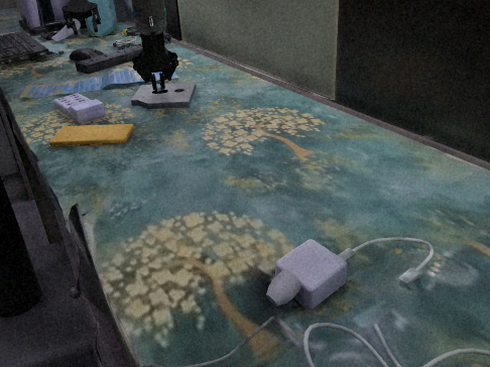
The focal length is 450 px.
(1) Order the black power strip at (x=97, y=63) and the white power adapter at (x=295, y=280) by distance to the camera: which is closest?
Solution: Of the black power strip at (x=97, y=63) and the white power adapter at (x=295, y=280), the camera is closer to the white power adapter.
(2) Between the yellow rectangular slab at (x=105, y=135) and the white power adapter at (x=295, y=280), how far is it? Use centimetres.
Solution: The straight-line distance between the white power adapter at (x=295, y=280) and the yellow rectangular slab at (x=105, y=135) is 50.2 centimeters.
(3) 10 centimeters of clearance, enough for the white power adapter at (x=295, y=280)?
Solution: Yes.
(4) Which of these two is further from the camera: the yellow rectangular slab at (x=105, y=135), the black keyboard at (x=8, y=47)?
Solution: Given the yellow rectangular slab at (x=105, y=135) and the black keyboard at (x=8, y=47), the farther one from the lens is the black keyboard.
